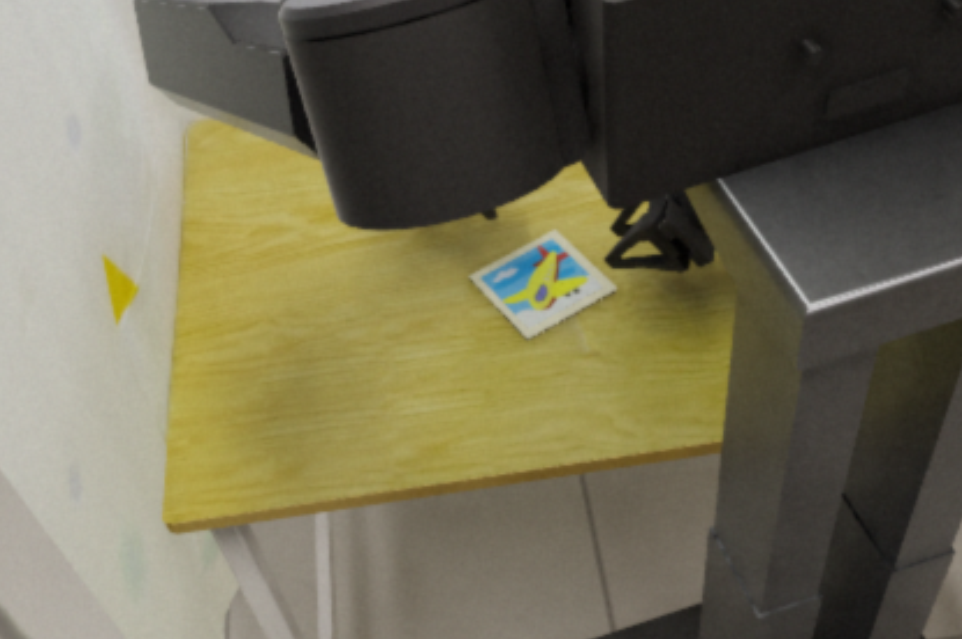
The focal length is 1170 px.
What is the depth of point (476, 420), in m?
1.112
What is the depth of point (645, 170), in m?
0.566
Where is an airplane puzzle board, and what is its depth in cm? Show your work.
Position in the image: (564, 244)
Edge pixels: (496, 309), (587, 259)
Size in pixels = √((587 − 496)² + (309 − 259)²) = 104 px
Real size ≈ 11.1 cm
Distance from the camera = focal length × real size ÷ size in pixels = 1170 × 11.1 ÷ 104 = 124.9 cm
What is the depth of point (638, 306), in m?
1.167
